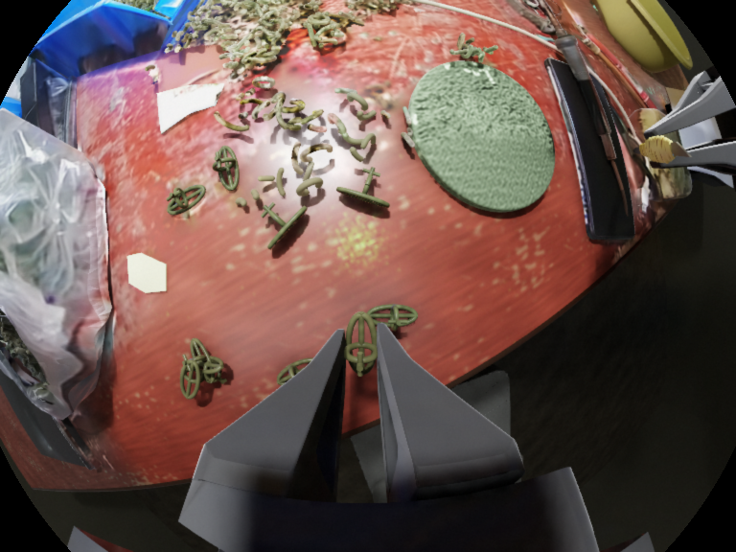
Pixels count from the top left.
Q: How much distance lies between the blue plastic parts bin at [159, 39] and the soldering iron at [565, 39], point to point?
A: 330 mm
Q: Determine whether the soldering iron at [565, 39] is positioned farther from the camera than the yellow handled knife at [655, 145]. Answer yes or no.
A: Yes
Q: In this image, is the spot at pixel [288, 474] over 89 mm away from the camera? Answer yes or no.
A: No
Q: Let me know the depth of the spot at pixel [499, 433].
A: 41 mm
